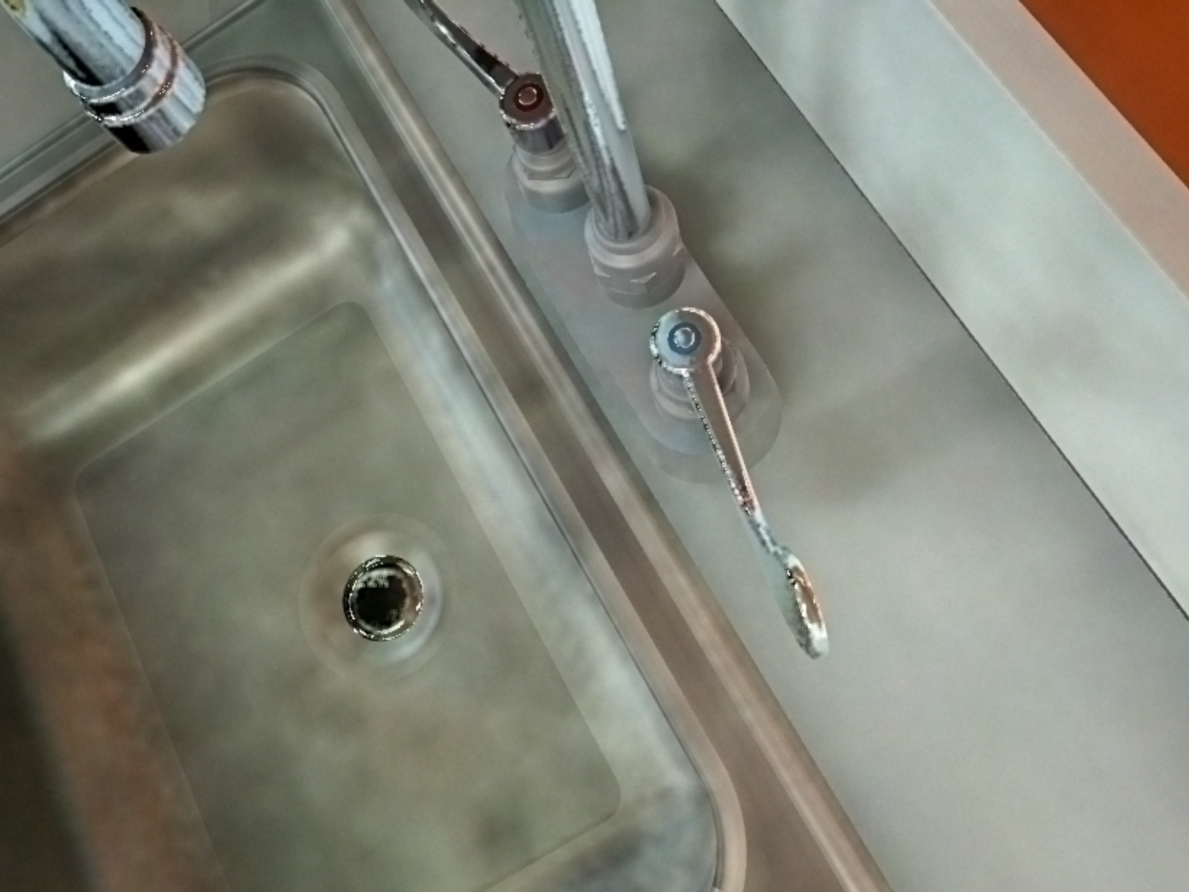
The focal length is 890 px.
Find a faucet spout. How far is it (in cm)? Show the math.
Location: (129, 83)
Edges: (68, 88), (152, 20)
Size in pixels = sqrt((152 - 68)^2 + (88 - 20)^2) = 108 px
Actual size ≈ 2.1 cm
Distance = focal length * actual size / size in pixels = 890 * 2.1 / 108 = 17.3 cm
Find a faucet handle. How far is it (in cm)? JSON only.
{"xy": [525, 119], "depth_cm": 29.0}
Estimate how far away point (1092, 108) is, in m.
0.215
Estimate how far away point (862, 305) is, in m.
0.323
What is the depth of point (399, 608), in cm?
46.5
